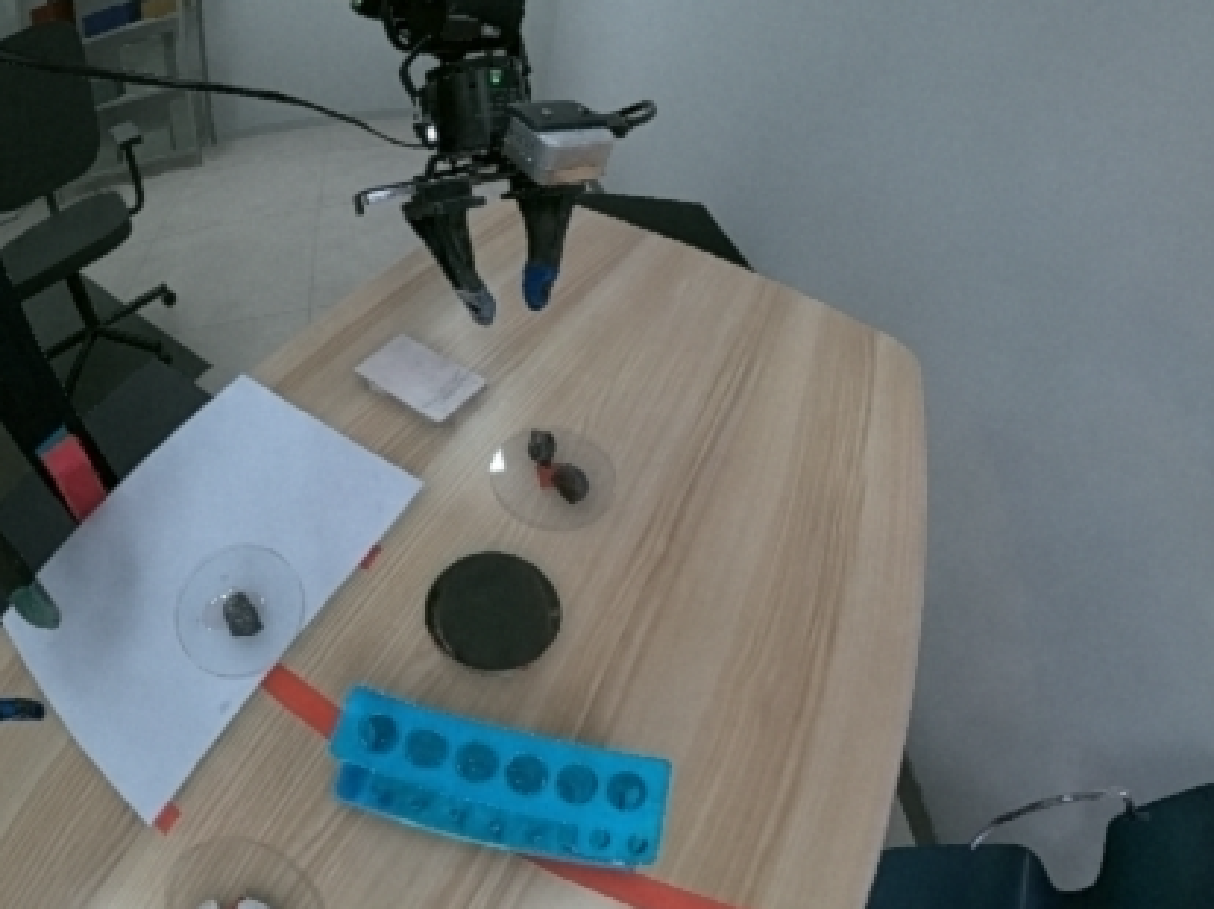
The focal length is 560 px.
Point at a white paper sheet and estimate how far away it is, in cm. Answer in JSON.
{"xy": [133, 546], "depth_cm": 30.6}
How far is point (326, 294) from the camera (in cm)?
171.2
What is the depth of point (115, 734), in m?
0.225
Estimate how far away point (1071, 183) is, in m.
0.512
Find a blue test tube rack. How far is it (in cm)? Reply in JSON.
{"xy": [444, 766], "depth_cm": 20.5}
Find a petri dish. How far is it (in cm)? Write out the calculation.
Position in the image: (497, 626)
Edge pixels: (422, 611), (565, 611)
Size in the image = 565 - 422 = 143 px
Physical size ≈ 8.9 cm
Depth = focal length × physical size / size in the image = 560 × 8.9 / 143 = 34.9 cm
